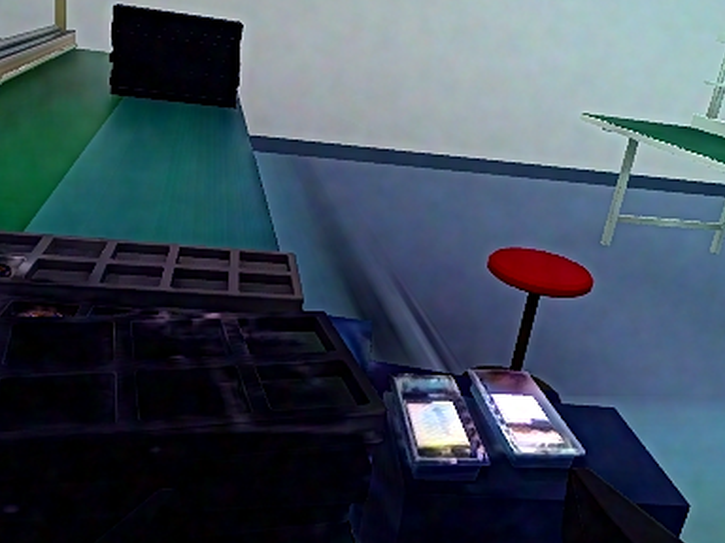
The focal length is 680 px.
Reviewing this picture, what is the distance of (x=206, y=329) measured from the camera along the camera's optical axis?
21.18 inches

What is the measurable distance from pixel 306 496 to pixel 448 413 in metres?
0.43

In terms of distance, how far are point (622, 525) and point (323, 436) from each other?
366mm

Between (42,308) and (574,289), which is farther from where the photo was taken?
(574,289)

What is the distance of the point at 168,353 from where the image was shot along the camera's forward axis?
0.51m

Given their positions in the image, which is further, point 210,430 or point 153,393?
point 153,393

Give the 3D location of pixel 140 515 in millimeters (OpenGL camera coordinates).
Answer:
(-31, -34, -98)

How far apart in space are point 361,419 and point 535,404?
493 millimetres

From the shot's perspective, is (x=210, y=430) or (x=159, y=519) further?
(x=210, y=430)

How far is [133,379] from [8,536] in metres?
0.11

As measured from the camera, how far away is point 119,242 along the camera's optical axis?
2.826 feet

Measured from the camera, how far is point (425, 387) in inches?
35.29

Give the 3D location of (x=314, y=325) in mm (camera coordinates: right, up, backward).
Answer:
(-40, -45, -568)

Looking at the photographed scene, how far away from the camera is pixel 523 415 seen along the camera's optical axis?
0.85 meters

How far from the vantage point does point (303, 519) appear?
0.44m

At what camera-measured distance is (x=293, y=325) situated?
56.2cm

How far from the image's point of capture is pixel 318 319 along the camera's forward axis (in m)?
0.56
